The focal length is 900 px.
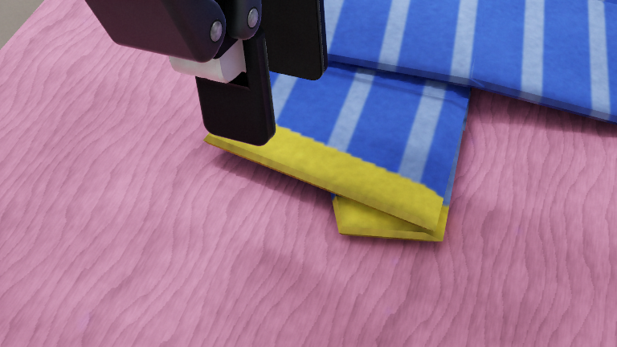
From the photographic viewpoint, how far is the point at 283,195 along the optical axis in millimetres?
296

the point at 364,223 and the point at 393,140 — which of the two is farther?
the point at 393,140

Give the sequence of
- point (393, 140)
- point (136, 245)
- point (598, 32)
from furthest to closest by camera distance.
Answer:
point (598, 32), point (393, 140), point (136, 245)

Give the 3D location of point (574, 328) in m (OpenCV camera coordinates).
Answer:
(0.078, 0.045, 0.264)

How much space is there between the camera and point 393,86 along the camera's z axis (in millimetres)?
326

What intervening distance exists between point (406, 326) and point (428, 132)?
0.077m

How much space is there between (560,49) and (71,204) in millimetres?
191

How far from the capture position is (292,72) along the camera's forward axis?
0.953ft

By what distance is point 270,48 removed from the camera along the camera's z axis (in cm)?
28.9

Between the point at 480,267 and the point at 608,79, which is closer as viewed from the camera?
the point at 480,267

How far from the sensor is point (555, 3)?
1.208 feet

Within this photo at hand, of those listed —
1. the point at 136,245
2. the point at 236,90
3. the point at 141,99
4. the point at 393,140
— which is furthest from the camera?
the point at 141,99

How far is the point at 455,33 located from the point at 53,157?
15.5 centimetres

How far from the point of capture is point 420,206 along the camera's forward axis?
0.284 meters

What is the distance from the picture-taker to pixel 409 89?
12.83 inches

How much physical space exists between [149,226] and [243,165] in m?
0.041

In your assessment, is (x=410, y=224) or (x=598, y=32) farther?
(x=598, y=32)

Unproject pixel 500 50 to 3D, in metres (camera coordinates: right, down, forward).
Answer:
(0.072, -0.046, 0.340)

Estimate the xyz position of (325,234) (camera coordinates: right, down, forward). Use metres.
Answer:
(0.005, 0.019, 0.285)

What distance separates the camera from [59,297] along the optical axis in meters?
0.261

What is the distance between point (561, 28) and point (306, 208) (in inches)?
5.42

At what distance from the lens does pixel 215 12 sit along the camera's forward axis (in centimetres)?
21.3

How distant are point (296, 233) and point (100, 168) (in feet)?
0.230
